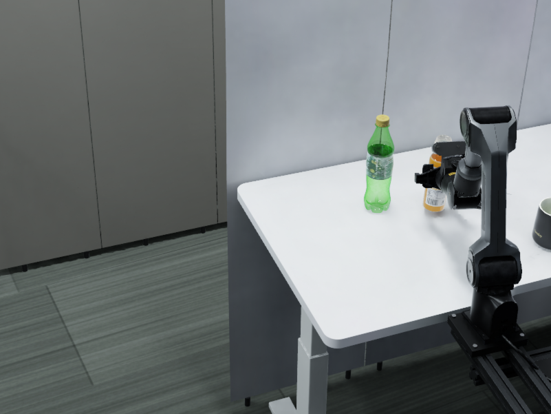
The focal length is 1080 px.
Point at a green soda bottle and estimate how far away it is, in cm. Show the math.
Position in the image: (377, 189)
Endpoints: (365, 167), (392, 169)
Size in the image = sqrt((392 - 365)^2 + (169 - 167)^2) = 27 px
True size ≈ 6.2 cm
Distance from the camera = focal length * true size / size in the image = 1080 * 6.2 / 27 = 248.0 cm
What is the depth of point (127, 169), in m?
3.456
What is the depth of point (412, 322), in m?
2.216
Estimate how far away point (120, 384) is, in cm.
307.2
